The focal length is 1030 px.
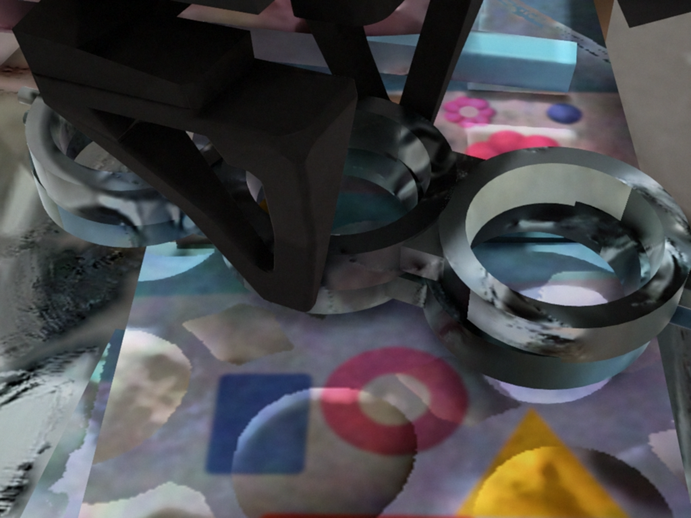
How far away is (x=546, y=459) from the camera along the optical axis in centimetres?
24.0

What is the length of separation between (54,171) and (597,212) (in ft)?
0.452

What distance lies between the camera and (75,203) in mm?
262

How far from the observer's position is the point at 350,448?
24.5cm

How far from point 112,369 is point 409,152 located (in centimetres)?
12.8

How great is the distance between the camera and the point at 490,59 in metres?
0.310

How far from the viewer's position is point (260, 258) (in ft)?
0.794

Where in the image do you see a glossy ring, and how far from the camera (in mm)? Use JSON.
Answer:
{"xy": [443, 241], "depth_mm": 240}

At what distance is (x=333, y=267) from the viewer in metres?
0.241

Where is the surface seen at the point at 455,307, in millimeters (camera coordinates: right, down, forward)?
(26, 11, 241)

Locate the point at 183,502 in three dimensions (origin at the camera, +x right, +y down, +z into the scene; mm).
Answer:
(-37, 56, 237)

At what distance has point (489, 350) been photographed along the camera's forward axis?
9.27 inches

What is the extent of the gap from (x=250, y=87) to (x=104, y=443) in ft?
0.344

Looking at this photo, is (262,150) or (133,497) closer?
(262,150)

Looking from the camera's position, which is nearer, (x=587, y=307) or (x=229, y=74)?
(x=229, y=74)

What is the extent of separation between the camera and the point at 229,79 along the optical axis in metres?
0.191

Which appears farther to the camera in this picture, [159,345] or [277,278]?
[159,345]

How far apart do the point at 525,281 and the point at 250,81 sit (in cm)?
11.5
